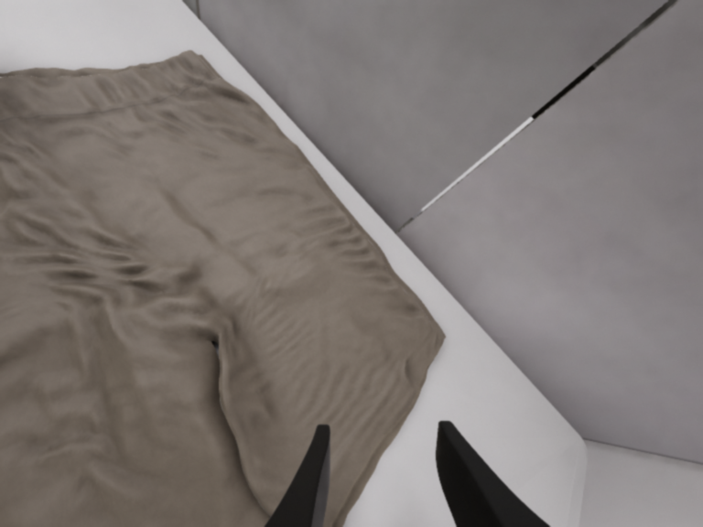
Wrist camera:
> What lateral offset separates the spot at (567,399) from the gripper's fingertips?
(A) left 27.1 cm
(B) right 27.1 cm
(B) right 27.1 cm
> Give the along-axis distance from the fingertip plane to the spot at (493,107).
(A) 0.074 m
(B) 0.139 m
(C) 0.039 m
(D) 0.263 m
(B) 0.139 m
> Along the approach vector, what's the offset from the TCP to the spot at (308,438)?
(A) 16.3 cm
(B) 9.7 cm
(B) 9.7 cm
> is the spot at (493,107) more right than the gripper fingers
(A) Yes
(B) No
(A) Yes
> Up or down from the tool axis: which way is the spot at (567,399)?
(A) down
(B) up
(A) down
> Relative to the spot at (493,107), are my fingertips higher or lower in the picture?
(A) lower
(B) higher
(A) lower
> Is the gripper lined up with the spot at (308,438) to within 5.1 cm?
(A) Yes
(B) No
(B) No
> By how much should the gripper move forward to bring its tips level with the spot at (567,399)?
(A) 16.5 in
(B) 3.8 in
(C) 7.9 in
(C) 7.9 in
